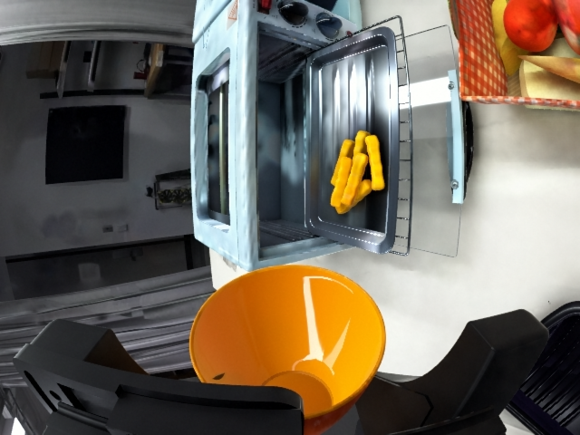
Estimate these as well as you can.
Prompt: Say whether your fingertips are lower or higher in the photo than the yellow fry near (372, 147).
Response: lower

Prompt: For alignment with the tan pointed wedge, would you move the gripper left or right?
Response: right

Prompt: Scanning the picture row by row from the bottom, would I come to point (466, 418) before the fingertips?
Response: yes

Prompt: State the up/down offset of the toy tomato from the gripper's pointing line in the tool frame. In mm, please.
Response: up 234 mm

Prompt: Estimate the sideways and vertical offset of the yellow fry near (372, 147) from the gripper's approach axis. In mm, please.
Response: right 79 mm, up 111 mm

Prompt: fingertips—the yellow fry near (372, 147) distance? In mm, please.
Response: 205 mm

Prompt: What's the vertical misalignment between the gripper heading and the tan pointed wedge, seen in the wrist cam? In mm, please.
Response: up 197 mm

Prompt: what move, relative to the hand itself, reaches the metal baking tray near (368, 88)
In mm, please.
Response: right 81 mm, up 170 mm, forward 178 mm

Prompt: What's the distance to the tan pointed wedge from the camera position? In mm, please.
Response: 120 mm

